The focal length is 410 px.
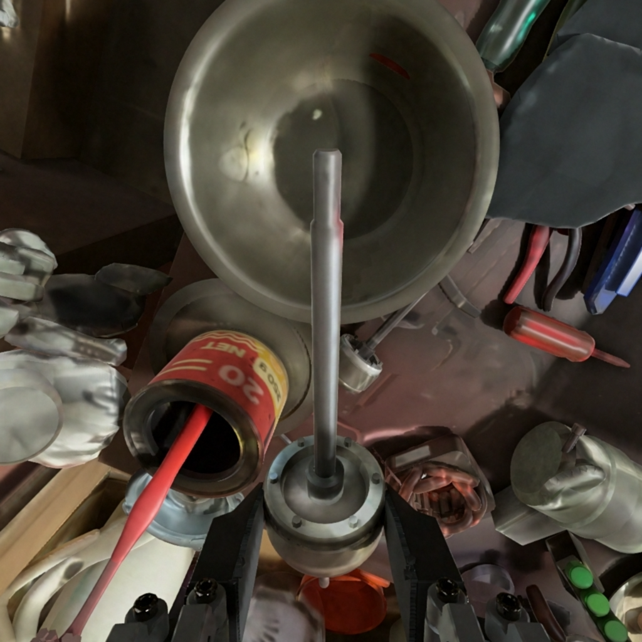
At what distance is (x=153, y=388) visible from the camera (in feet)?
0.741

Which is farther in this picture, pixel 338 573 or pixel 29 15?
pixel 29 15

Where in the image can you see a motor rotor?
(311, 481)

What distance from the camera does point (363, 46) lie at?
0.777 feet

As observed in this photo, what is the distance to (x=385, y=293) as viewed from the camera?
0.812 ft

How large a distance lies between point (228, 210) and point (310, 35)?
11.2 cm

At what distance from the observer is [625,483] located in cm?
29.2

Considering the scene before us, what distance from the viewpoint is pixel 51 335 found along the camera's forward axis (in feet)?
0.803

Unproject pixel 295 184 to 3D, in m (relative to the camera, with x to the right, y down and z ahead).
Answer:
(-0.019, -0.100, 0.298)

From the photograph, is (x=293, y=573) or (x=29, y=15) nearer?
(x=293, y=573)

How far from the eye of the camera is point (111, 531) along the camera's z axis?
42.4cm

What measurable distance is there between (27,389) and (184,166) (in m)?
0.141

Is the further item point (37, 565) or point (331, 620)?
point (331, 620)

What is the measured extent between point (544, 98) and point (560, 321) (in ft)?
0.511

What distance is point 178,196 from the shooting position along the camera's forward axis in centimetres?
23.9

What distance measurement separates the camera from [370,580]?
0.483 m

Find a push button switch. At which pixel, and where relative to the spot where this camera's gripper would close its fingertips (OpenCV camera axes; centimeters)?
(584,573), offset (21.5, 14.1, 16.9)

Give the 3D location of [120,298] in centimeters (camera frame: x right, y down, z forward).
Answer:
(-14.9, -1.7, 30.2)

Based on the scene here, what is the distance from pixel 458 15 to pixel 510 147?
8.9 centimetres

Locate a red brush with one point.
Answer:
(189, 434)
